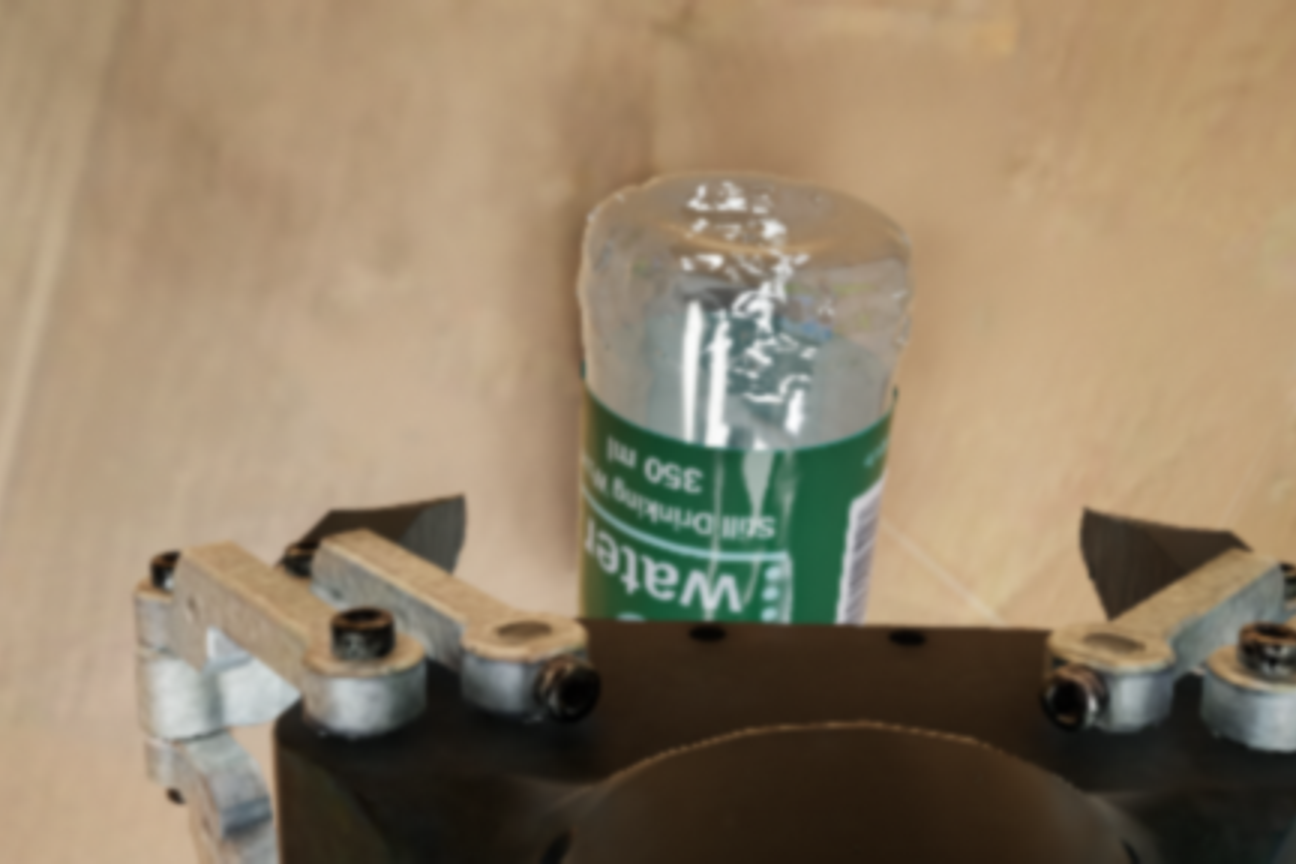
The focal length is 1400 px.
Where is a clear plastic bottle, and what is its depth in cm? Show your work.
Pixel: (778, 352)
Endpoints: (582, 395), (896, 398)
Span in pixels = √((896 − 582)² + (398 − 395)²) = 314 px
Actual span ≈ 5.3 cm
Distance from the camera = focal length × actual span / span in pixels = 1400 × 5.3 / 314 = 23.6 cm
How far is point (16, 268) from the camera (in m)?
0.217
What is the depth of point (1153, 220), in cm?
30.9
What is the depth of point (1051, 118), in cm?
28.5
